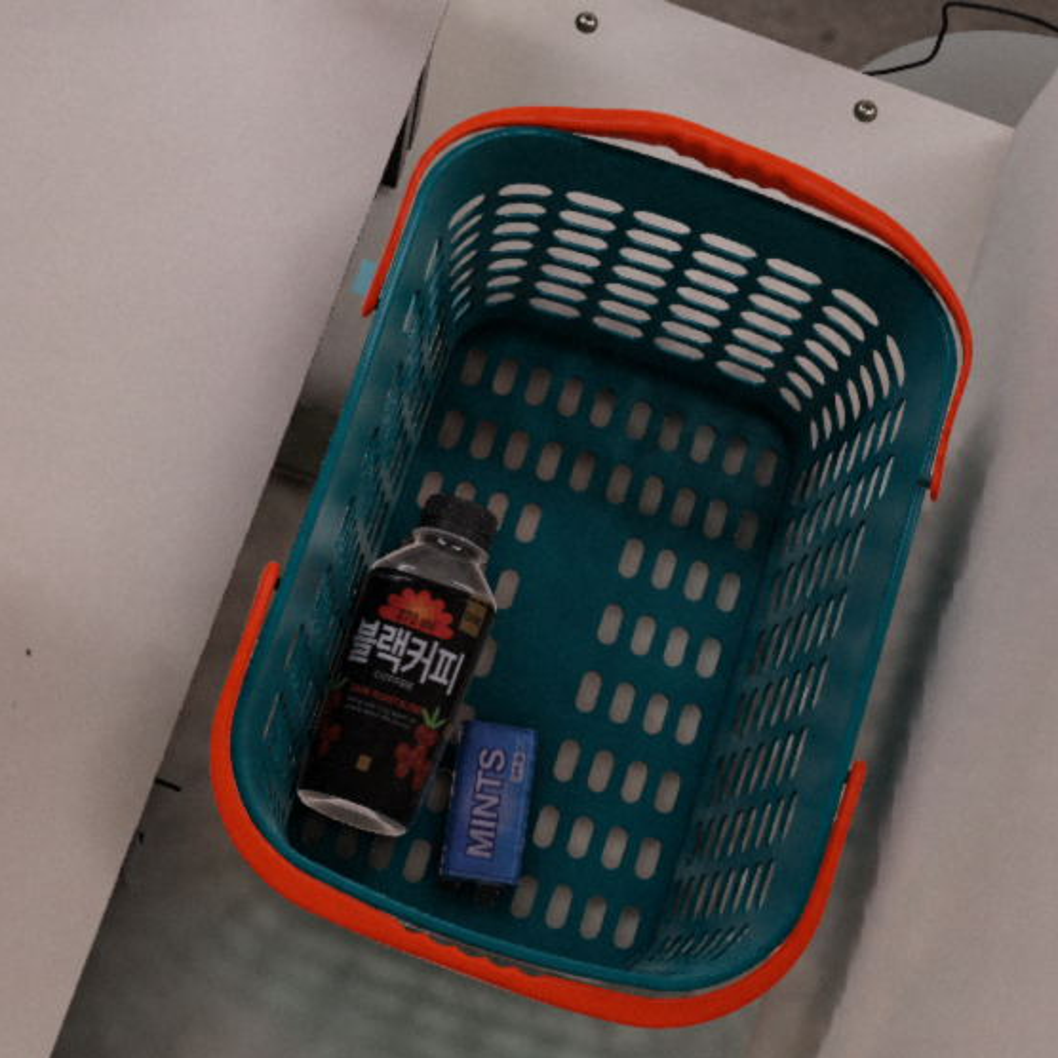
Operator: Can I get the width of the coffee bottle seen at 375,722 in cm?
Robot: approximately 6.4 centimetres
Operator: How long is it, the coffee bottle seen at 375,722 in cm?
Robot: approximately 15.1 centimetres
Operator: How long would a straight line from the coffee bottle seen at 375,722 to the teal basket seen at 514,695 be in cm?
Robot: approximately 10.3 centimetres
